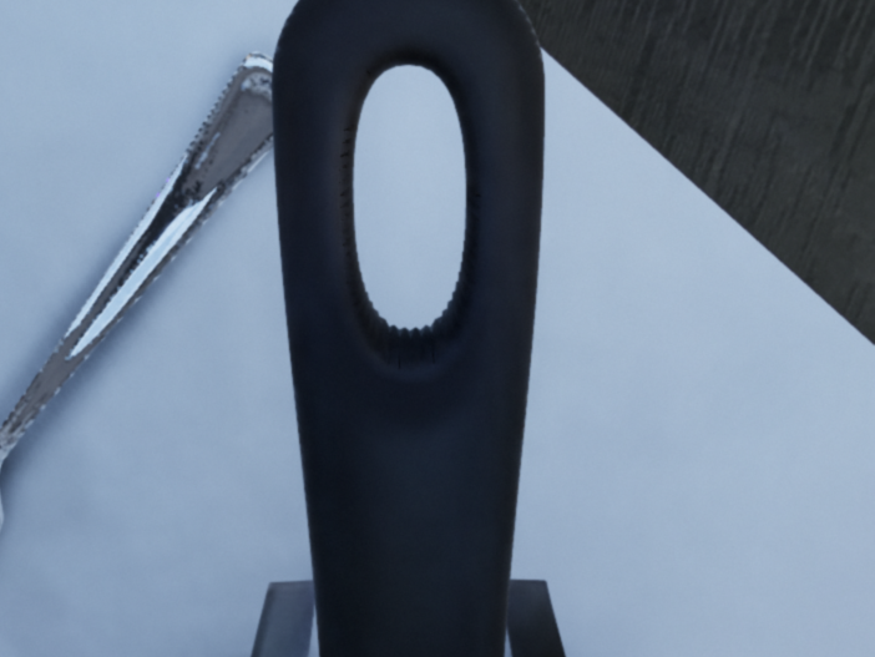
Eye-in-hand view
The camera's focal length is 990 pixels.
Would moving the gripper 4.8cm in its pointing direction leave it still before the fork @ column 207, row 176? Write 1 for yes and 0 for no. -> 1
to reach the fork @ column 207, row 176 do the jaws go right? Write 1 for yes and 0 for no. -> 0
